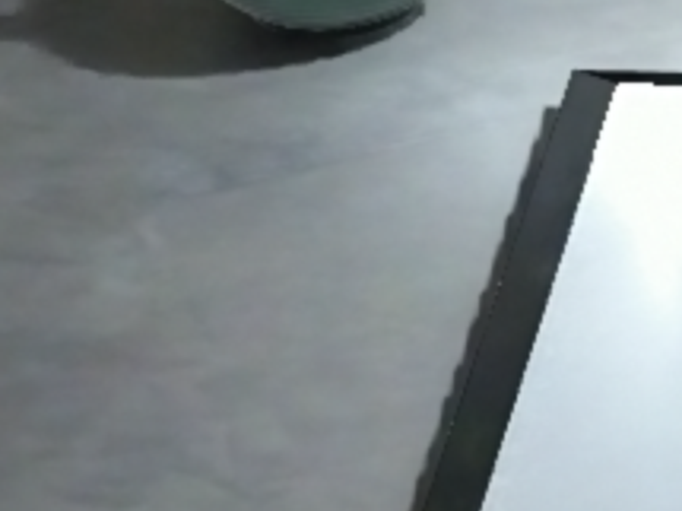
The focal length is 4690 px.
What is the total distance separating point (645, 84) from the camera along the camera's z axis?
76.23 inches

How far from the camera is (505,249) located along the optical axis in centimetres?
185.4

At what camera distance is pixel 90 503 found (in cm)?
171.3

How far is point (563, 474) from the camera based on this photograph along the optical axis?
1671mm

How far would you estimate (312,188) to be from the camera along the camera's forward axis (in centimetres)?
191.5

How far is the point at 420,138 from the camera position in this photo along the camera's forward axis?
1946mm

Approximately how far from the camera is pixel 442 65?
200.4 centimetres
